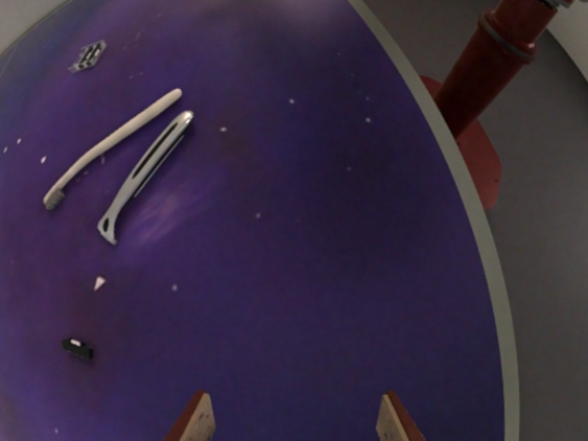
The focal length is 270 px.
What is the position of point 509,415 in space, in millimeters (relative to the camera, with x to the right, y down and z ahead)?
(197, 178, 141)

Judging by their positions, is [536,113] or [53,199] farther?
[536,113]

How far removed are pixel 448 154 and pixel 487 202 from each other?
2.381 ft

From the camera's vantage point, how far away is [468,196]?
19.3 cm

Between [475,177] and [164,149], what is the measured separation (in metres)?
0.905

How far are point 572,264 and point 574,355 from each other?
52.8 cm

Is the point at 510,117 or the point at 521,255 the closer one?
the point at 521,255

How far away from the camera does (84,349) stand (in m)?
0.161

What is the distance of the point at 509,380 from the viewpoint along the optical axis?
0.496 feet

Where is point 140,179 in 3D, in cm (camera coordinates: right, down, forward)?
(-12.4, -3.4, 19.1)

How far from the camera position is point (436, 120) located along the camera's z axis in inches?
8.32

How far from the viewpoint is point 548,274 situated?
87.9 centimetres

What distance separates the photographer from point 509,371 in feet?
0.504

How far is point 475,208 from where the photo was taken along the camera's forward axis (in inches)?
7.49

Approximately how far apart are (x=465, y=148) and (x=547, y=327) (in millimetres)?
1006

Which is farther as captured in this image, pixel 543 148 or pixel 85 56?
pixel 543 148

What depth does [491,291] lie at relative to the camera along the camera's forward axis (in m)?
0.173

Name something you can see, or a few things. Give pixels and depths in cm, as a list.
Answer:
- silver razor handle [122,199]: 18.6 cm
- black bar [74,349]: 16.1 cm
- white toothbrush [114,138]: 20.5 cm
